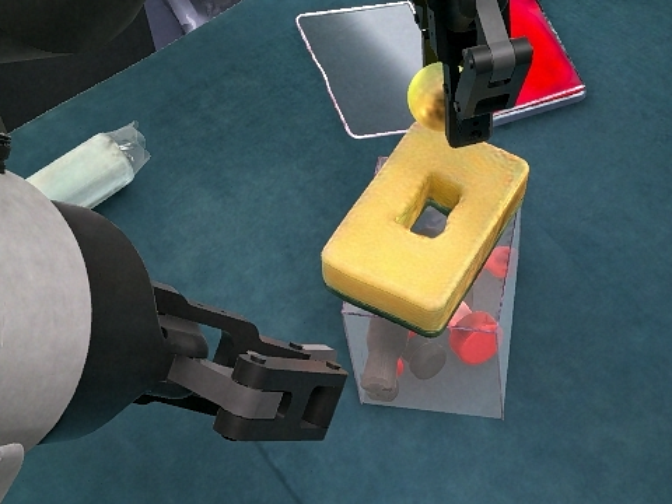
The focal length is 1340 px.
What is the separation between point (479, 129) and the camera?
2.060 ft

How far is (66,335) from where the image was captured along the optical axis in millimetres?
347

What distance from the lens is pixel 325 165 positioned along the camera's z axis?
2.827 feet

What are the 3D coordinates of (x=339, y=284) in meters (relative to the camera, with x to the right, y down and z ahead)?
(0.002, 0.017, 0.680)

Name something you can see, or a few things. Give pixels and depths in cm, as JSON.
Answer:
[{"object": "yellow sponge", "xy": [389, 262], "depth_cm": 66.6}, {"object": "clear box", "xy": [448, 364], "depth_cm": 70.3}]

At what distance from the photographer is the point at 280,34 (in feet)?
3.097

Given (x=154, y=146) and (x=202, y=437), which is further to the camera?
(x=154, y=146)

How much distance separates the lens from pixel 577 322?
0.768 meters

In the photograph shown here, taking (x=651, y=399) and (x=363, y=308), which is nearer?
(x=363, y=308)

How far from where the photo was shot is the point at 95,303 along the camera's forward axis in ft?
1.222

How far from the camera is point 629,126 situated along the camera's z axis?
860mm

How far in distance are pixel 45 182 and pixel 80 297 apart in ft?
1.597

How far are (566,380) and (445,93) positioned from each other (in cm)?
21.4

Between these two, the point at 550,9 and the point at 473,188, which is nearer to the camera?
the point at 473,188

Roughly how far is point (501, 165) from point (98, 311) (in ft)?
1.202

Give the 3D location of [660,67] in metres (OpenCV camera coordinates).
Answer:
(0.216, -0.123, 0.890)

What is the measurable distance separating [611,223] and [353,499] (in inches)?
9.43

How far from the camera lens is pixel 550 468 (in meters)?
0.712
